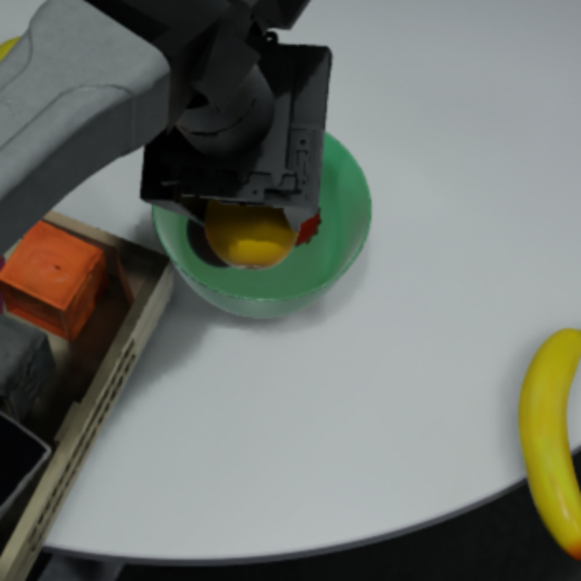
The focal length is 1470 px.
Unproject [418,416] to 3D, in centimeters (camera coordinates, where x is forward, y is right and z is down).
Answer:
(106.3, 9.3, 9.2)

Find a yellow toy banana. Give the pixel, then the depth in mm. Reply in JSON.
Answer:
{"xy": [552, 479], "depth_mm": 1010}

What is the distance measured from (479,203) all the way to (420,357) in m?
0.14

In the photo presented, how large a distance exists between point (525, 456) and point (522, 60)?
0.36m

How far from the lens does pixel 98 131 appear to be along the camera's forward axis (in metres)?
0.67

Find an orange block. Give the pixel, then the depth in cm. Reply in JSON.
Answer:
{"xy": [38, 284], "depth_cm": 103.7}

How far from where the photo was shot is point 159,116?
0.70 metres

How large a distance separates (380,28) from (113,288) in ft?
1.04

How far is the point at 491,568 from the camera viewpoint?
1.77m

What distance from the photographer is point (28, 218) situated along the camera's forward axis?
66.7 centimetres

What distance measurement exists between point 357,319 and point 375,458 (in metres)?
0.11

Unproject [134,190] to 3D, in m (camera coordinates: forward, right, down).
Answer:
(1.139, -0.118, -0.075)

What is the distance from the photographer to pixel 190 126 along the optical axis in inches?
31.66

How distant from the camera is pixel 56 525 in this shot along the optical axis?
1.02 meters

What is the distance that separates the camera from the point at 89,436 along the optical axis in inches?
40.68

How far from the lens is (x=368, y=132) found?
117.1cm
